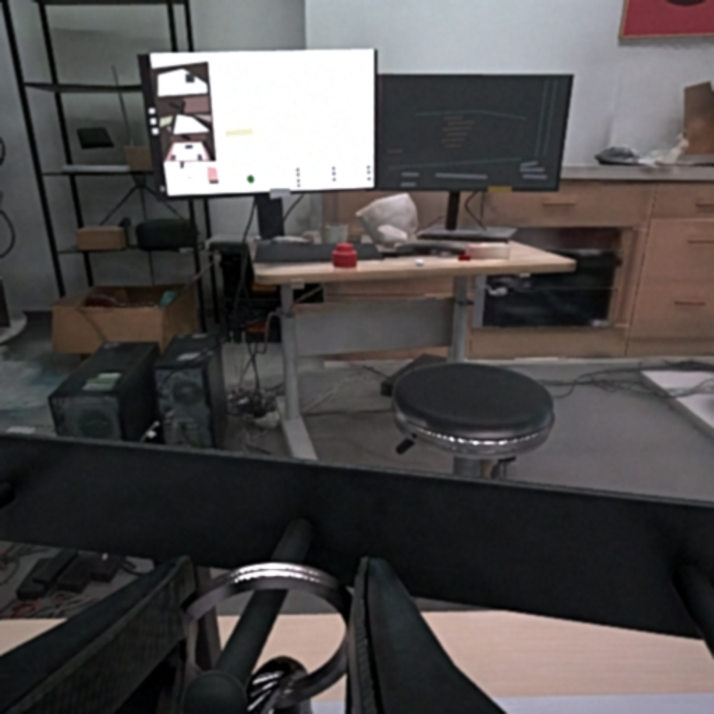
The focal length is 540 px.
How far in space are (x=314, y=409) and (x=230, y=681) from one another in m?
1.974

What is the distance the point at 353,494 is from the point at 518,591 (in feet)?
0.111

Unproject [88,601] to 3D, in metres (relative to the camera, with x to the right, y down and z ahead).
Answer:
(-0.568, 0.518, 1.145)

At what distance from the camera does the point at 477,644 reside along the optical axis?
0.319 metres

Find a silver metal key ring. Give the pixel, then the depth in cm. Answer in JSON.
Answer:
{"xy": [301, 582], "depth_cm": 7.6}

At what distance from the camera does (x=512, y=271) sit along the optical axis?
1.387 meters

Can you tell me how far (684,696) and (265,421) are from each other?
1.657 metres

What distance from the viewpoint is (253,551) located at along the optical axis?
0.344 ft

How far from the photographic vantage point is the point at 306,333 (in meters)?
1.702

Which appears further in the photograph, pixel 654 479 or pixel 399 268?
pixel 654 479

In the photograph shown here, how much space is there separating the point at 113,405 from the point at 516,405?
943mm

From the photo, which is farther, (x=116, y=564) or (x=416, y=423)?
(x=116, y=564)

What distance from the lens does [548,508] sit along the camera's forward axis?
91 millimetres

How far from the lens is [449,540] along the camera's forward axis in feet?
0.315

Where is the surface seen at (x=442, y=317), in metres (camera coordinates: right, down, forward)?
(0.286, -0.132, 1.802)

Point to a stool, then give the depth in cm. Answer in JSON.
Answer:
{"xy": [452, 414], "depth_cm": 97.1}

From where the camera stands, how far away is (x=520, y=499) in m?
0.092

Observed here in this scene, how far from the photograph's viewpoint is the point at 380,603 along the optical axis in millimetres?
68

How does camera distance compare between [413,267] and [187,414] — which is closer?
[413,267]
